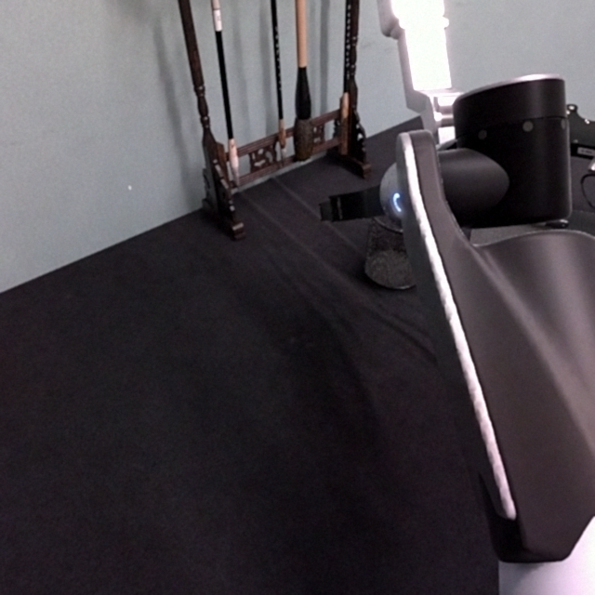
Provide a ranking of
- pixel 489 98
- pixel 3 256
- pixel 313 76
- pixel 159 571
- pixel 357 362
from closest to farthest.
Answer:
pixel 489 98, pixel 159 571, pixel 357 362, pixel 3 256, pixel 313 76

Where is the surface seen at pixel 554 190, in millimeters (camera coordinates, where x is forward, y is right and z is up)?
(255, 133, 56)

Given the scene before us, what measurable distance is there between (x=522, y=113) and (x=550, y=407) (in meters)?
0.15

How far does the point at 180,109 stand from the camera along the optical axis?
0.68 metres

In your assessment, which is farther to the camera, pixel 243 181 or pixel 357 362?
pixel 243 181

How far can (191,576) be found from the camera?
41.8cm

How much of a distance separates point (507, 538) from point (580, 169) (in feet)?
2.63

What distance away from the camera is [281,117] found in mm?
689

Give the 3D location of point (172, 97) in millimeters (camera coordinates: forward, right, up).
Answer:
(659, -168, 268)

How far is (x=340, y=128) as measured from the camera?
79.4 centimetres

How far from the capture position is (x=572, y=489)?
185 millimetres

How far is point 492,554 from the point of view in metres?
0.42

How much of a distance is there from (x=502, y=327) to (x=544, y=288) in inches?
0.98

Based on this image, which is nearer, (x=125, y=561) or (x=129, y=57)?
(x=125, y=561)

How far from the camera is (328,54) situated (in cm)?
77.0

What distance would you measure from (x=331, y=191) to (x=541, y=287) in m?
0.62

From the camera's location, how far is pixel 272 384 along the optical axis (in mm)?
550
